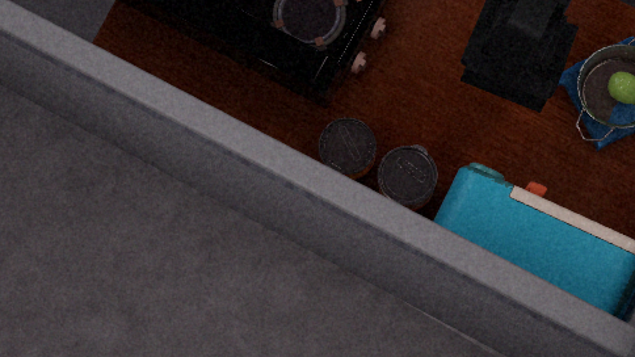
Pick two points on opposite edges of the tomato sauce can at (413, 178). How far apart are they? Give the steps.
True span ~ 6.8 cm
Edge pixels: (380, 162), (434, 189)
Span in the image = sqrt((434 - 380)**2 + (189 - 162)**2) = 60 px
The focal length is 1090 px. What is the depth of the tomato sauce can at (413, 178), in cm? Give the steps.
Distance = focal length * true span / span in the image = 1090 * 6.8 / 60 = 123.5 cm
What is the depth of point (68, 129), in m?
2.159
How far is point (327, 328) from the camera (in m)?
2.056
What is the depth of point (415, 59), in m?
1.344
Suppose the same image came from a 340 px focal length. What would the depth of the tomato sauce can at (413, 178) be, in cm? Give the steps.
Distance = focal length * true span / span in the image = 340 * 6.8 / 60 = 38.5 cm
